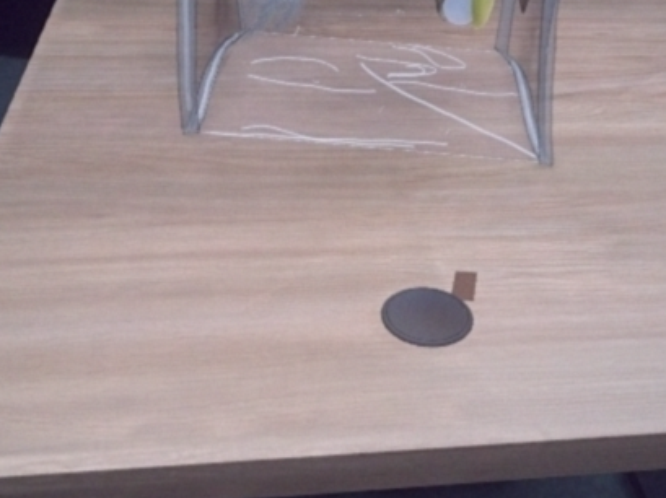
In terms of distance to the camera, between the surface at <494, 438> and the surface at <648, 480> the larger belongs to the surface at <648, 480>.
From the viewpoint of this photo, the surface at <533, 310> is 47 centimetres away.
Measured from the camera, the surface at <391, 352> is 44 centimetres away.
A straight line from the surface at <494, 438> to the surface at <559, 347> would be 7 centimetres long.
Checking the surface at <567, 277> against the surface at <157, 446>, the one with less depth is the surface at <157, 446>.
